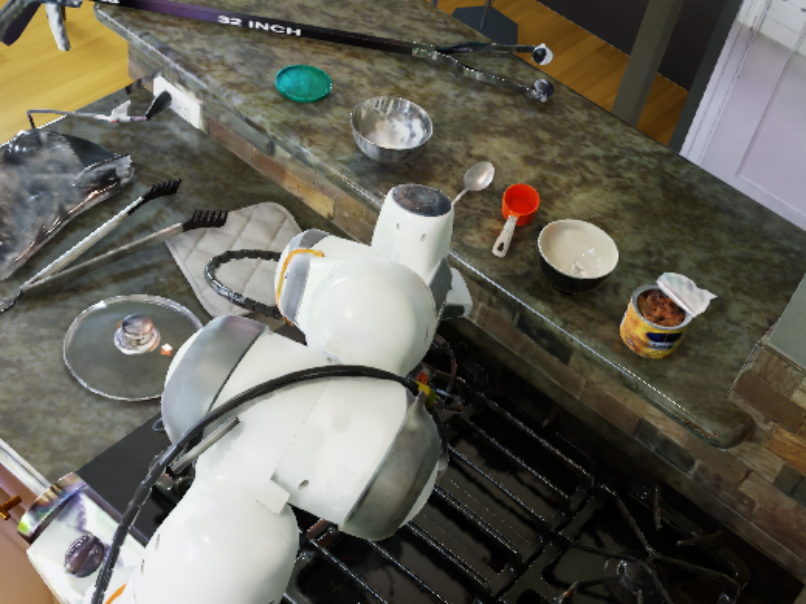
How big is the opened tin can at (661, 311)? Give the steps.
True size ≈ 12.7 cm
Edge pixels: (633, 351), (686, 277)
Apparent size = √((686 − 633)² + (351 − 277)²) = 91 px
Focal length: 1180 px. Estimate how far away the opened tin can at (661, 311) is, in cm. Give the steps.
Depth = focal length × true size / apparent size = 1180 × 12.7 / 91 = 164.7 cm
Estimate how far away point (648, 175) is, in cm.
186.2
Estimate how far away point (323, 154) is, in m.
1.749
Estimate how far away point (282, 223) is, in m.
1.855
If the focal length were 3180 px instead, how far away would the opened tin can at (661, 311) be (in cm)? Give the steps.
Depth = focal length × true size / apparent size = 3180 × 12.7 / 91 = 443.8 cm
